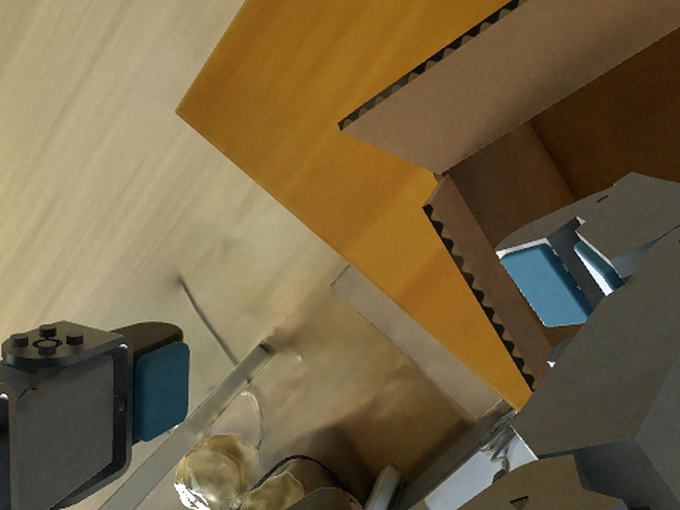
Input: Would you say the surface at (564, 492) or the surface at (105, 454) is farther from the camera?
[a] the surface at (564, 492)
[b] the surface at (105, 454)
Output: [b]
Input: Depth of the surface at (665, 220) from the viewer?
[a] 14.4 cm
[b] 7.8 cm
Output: [a]
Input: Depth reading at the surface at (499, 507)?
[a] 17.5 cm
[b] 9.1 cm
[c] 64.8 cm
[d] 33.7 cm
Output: [b]
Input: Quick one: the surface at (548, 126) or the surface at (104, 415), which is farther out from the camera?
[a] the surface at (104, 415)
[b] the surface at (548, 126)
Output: [b]
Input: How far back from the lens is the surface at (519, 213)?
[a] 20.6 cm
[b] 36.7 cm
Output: [b]
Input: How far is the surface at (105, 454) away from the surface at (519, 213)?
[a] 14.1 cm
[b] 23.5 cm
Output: [b]
